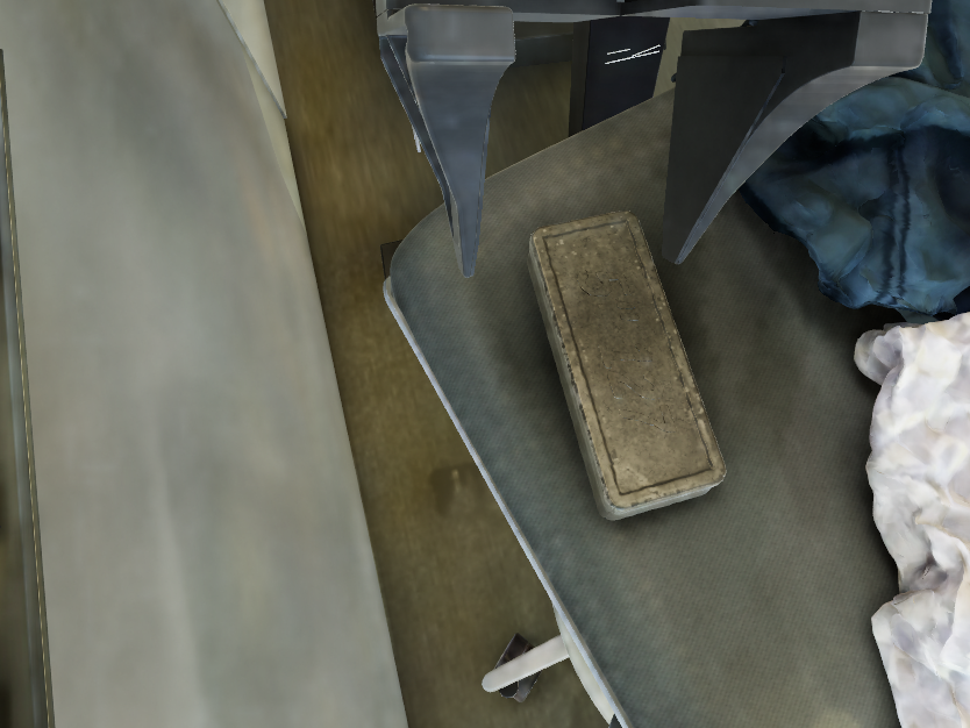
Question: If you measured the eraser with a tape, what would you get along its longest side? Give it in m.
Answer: About 0.128 meters

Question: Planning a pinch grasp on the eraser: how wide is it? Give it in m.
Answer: About 0.055 meters

